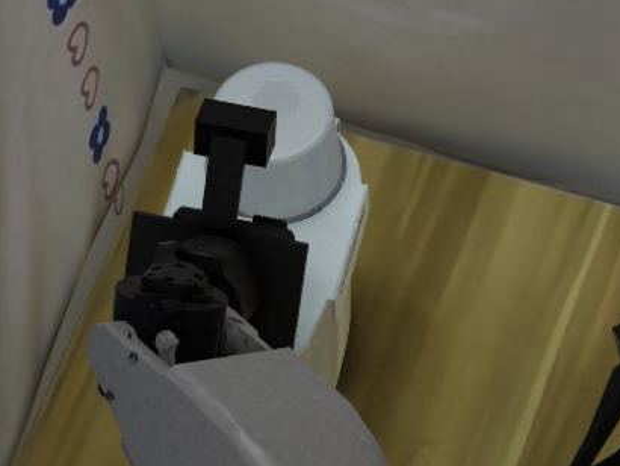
The real-world distance between the spot at pixel column 530, row 289 and the spot at pixel column 404, row 220 is approximately 0.3 ft.
From the lens, the spot at pixel column 530, row 289 is about 9.0 ft away.
The spot at pixel column 404, row 220 appears at a camera distance of 9.1 ft.
The camera's distance to the spot at pixel column 171, row 138 comes out to 9.2 ft.
The camera is separated from the spot at pixel column 171, row 369 by 7.5 ft.
The camera sees the spot at pixel column 422, row 306 at a depth of 9.0 ft.
The distance separating the spot at pixel column 171, row 369 and the spot at pixel column 316, row 224 is roughly 1.0 ft.
Going straight from the spot at pixel column 344, row 247 to the spot at pixel column 171, row 138 covers 0.9 ft.
